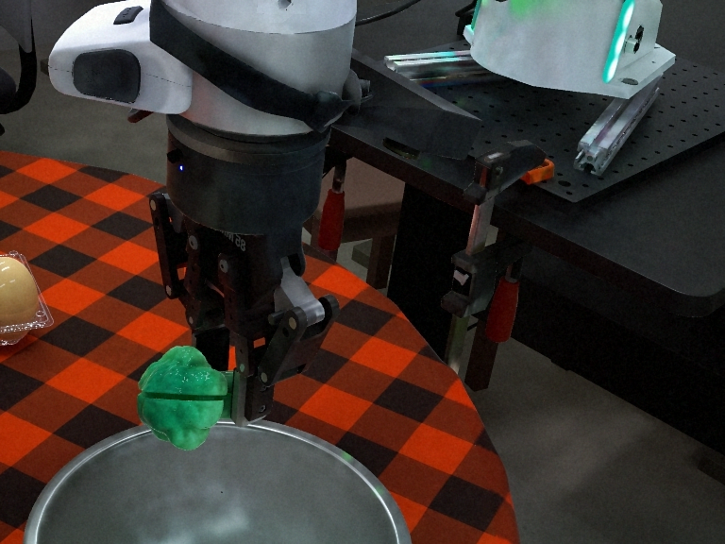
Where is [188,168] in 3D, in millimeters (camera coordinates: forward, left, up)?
(495, 79, 47)

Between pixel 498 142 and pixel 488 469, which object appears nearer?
pixel 488 469

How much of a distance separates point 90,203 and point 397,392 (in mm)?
367

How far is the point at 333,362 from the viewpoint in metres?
0.845

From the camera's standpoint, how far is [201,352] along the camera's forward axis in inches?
23.27

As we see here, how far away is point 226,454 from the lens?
0.648m

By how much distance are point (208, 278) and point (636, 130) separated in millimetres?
610

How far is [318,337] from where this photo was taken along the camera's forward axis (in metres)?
0.528

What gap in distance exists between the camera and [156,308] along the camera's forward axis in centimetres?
87.5

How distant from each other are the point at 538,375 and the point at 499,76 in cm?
119.0

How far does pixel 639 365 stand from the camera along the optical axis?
1504mm

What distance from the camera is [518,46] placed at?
0.979 m

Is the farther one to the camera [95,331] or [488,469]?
[95,331]

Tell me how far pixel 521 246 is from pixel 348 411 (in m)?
0.242

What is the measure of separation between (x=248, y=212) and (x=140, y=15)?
0.328 ft

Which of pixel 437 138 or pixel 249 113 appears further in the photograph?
pixel 437 138

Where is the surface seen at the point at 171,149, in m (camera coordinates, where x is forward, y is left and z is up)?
(0.504, 0.088, 0.056)

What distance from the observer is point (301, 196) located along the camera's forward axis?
1.663ft

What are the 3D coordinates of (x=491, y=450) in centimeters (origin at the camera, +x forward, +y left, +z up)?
(77.7, -9.1, -12.6)

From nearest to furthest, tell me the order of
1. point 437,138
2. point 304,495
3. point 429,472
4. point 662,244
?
point 437,138 → point 304,495 → point 429,472 → point 662,244

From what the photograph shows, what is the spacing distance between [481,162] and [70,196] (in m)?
0.396

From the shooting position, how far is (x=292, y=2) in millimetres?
446

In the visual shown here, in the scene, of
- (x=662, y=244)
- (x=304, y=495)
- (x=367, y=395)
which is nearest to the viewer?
(x=304, y=495)
